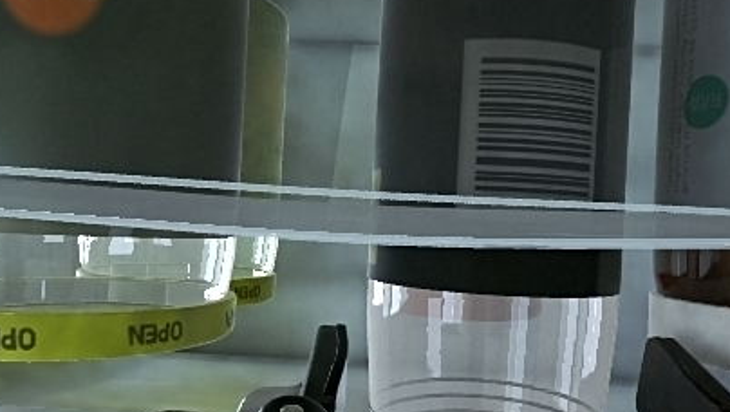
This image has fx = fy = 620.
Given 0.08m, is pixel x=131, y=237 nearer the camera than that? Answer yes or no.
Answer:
No.
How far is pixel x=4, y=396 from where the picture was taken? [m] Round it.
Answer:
Around 0.23m.
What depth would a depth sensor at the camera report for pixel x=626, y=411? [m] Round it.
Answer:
Around 0.27m.
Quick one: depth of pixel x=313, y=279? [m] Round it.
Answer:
Around 0.33m.
